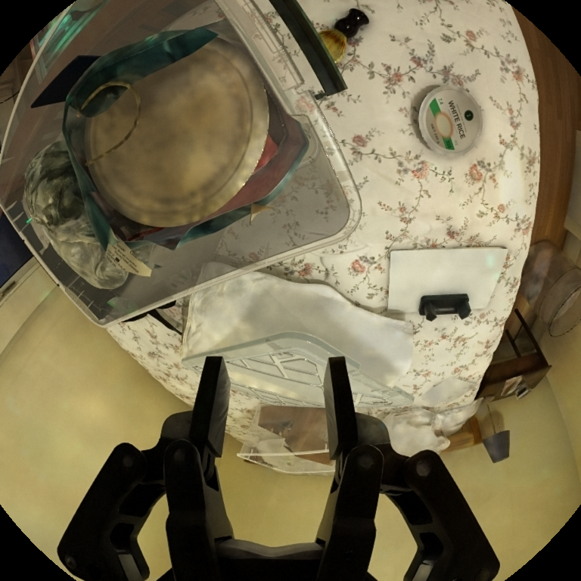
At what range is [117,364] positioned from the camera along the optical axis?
1.001 meters

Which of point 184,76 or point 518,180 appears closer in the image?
point 184,76

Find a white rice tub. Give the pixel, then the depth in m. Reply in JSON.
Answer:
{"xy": [455, 130], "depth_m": 0.280}

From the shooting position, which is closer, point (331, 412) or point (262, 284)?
point (331, 412)

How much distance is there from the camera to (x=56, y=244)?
0.306m

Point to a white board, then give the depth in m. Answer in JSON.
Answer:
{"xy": [461, 271], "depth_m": 0.487}

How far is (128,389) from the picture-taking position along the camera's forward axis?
103.5 cm

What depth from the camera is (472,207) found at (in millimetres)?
389

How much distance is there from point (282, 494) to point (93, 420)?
1.339 metres

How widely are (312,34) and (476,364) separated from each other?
101.1cm

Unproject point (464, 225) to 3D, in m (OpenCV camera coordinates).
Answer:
(0.363, -0.137, 0.420)

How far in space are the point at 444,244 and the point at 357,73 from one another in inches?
15.06

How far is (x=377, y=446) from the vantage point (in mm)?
67

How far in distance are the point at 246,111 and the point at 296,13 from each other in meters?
0.137

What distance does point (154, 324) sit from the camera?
75.2 centimetres

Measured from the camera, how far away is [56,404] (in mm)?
615

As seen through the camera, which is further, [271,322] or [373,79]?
[271,322]

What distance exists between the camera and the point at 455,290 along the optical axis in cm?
53.0

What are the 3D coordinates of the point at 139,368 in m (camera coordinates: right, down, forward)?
(-0.824, 0.428, 1.140)
